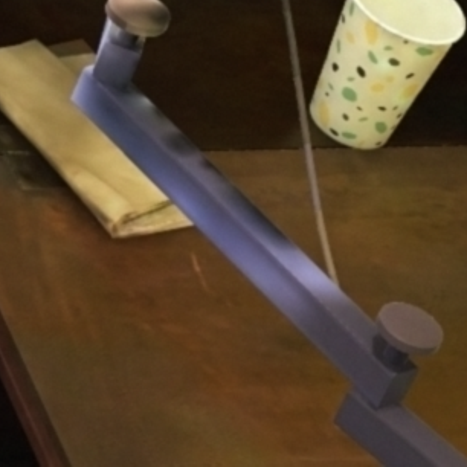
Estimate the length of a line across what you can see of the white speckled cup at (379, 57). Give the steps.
Real span ≈ 7.3 cm
Edge pixels: (337, 27), (422, 88)
Span in the image = √((422 − 337)² + (88 − 27)²) = 105 px
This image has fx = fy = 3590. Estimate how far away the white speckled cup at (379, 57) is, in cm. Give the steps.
Depth = focal length × real span ÷ span in the image = 3590 × 7.3 ÷ 105 = 249.6 cm
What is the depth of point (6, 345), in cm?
225.4
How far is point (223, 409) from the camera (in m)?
2.290
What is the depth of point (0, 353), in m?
2.248
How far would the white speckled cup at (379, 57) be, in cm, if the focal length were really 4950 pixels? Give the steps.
Depth = focal length × real span ÷ span in the image = 4950 × 7.3 ÷ 105 = 344.1 cm
